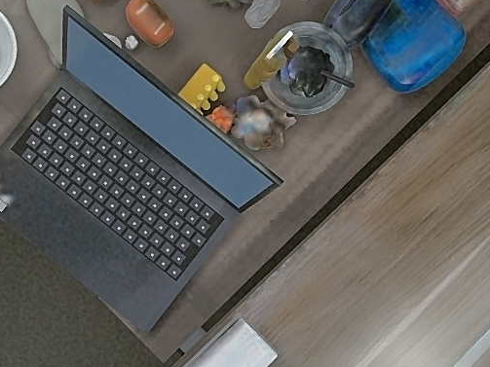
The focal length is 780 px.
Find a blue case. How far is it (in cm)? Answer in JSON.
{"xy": [395, 42], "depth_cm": 111.0}
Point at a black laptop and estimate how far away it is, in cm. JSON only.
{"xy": [119, 136], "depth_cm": 111.3}
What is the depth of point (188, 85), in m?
1.093
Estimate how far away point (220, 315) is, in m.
1.923
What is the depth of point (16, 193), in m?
1.101
